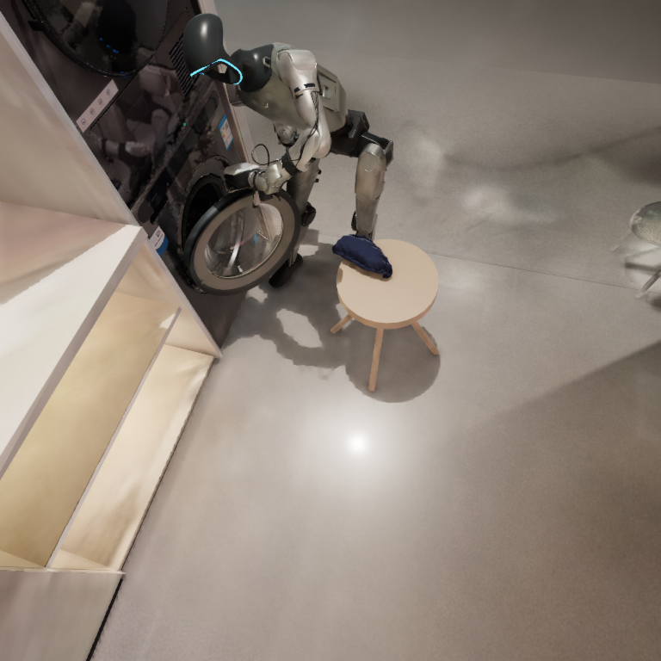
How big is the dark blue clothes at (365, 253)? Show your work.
True size ≈ 20.5 cm
Opposite edges: (339, 239), (392, 268)
Size in the image = √((392 − 339)² + (268 − 239)²) = 60 px
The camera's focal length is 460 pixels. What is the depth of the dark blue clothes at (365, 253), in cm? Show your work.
Depth = focal length × true size ÷ size in the image = 460 × 20.5 ÷ 60 = 157.2 cm
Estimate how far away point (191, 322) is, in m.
1.674
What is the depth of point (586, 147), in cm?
238.2
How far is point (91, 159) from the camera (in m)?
1.032
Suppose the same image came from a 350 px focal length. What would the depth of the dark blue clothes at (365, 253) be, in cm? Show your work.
Depth = focal length × true size ÷ size in the image = 350 × 20.5 ÷ 60 = 119.6 cm
